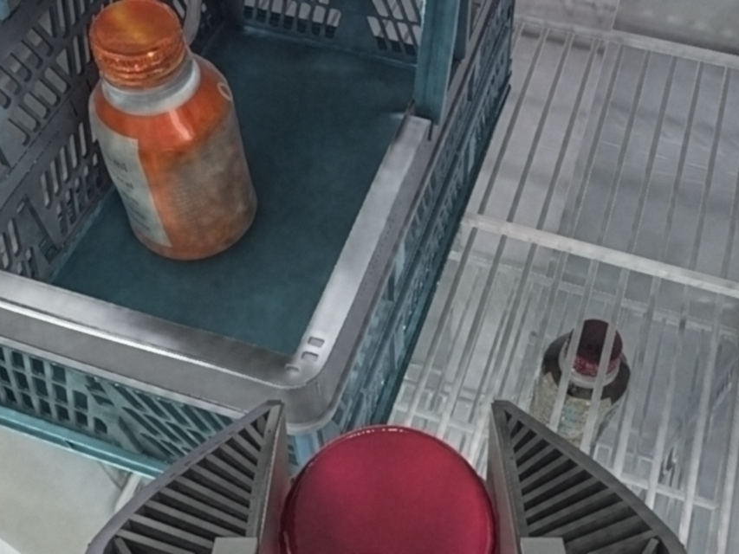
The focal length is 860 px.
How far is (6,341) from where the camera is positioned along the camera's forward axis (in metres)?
0.30

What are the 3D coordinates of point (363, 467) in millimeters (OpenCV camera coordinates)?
(-1, 34, 153)

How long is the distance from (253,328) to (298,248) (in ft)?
0.17

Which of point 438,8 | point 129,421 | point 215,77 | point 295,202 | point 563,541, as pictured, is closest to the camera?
point 563,541

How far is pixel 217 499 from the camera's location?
0.448ft

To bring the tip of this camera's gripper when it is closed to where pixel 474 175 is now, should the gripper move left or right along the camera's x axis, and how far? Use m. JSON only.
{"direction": "right", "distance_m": 0.055}

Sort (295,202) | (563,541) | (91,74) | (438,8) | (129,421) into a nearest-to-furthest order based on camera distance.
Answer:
1. (563,541)
2. (438,8)
3. (129,421)
4. (91,74)
5. (295,202)

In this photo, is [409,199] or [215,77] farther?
[215,77]

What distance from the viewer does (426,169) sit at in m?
0.34

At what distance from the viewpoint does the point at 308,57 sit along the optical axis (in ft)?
1.77

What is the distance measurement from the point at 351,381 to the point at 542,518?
20.6cm

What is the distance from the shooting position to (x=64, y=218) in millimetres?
454

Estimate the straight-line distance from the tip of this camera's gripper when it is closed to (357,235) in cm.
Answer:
13.0

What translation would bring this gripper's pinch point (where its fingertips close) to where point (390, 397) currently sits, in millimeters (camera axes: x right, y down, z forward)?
(6, 24, 245)

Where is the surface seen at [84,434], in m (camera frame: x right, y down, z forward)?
(-0.128, 0.071, 0.392)

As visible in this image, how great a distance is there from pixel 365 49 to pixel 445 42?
9.63 inches

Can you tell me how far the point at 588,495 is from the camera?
138 millimetres

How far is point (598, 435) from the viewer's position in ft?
2.19

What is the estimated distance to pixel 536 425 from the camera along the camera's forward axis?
0.15 m

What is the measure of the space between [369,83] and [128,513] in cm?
42.4

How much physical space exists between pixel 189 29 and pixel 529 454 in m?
0.37

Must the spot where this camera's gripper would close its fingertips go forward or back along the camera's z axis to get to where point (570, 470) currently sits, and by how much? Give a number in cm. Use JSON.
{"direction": "back", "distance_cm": 2.5}

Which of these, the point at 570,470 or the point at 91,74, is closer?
the point at 570,470

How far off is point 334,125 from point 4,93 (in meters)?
0.19

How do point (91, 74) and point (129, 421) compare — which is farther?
point (91, 74)

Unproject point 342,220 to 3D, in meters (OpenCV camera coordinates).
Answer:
(-0.015, -0.031, 0.470)

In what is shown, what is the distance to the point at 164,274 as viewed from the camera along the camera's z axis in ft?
1.49
